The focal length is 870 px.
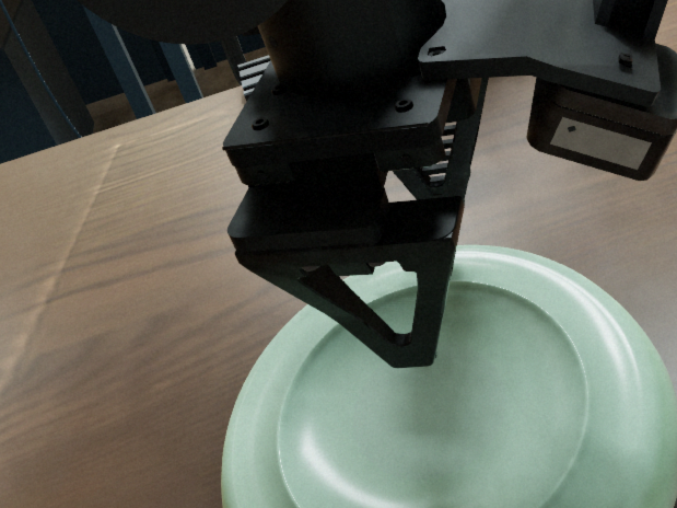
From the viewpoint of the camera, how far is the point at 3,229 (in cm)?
63.3

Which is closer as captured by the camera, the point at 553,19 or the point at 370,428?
the point at 553,19

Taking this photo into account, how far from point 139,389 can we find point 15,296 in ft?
0.493

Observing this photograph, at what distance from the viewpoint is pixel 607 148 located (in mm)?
248

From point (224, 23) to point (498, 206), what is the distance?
0.335 metres

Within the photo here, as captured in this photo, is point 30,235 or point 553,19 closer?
point 553,19

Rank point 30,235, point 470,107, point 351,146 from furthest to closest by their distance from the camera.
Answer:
point 30,235 → point 470,107 → point 351,146

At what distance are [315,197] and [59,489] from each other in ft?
0.754

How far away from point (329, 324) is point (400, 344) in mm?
81

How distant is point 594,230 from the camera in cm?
44.6

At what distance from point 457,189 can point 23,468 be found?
0.811ft

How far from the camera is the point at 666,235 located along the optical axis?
16.78 inches

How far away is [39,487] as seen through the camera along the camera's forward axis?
1.363 ft

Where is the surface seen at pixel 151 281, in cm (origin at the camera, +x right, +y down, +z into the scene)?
(-11.0, 1.6, 52.6)

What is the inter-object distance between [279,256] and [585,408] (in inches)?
5.05

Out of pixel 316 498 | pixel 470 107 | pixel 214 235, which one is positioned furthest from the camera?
pixel 214 235

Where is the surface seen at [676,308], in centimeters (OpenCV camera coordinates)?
(15.4, 2.5, 38.5)

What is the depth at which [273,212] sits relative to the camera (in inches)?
10.29

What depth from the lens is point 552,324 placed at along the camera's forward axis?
33.6 cm

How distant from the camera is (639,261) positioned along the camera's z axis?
0.417 m

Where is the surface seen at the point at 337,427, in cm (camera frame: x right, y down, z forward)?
(0.0, 6.7, 33.8)

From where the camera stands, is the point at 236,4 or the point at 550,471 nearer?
the point at 236,4

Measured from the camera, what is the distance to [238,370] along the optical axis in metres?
0.440
